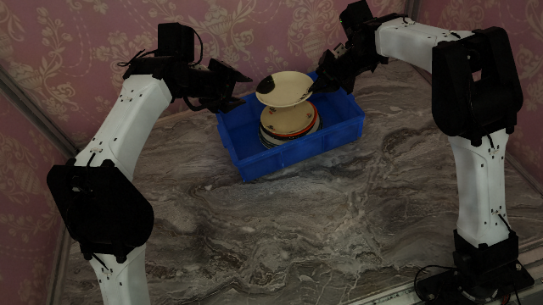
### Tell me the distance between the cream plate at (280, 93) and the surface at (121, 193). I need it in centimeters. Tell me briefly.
The distance separating the cream plate at (280, 93) and the surface at (121, 193) is roughly 53.5 cm.

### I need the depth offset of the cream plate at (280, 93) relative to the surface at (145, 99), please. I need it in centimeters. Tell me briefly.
Relative to the surface at (145, 99), the cream plate at (280, 93) is further back by 37.0 cm.

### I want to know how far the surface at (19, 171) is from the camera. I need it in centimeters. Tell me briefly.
From the lens, the surface at (19, 171) is about 85.9 cm away.

